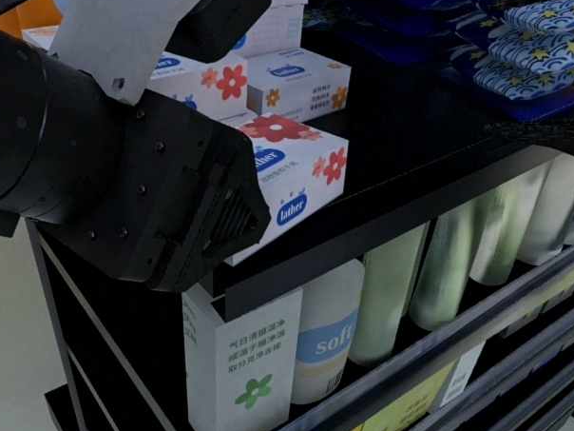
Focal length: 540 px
Who is nearer to the camera, the spot at 419,129 or the spot at 561,206? The spot at 419,129
How much distance separates the camera from the spot at 55,414? A rough figure will do. Roughly 131 centimetres
Could you estimate how far the spot at 476,364 is from the camera? A rough figure will do. Roughly 80 centimetres
Tell me the distance from the camera to the spot at 178,268. A rough figure will do. Roughly 20 centimetres
Does the camera see the spot at 263,222 from a shorter distance than the spot at 349,199? Reply YES or NO. YES
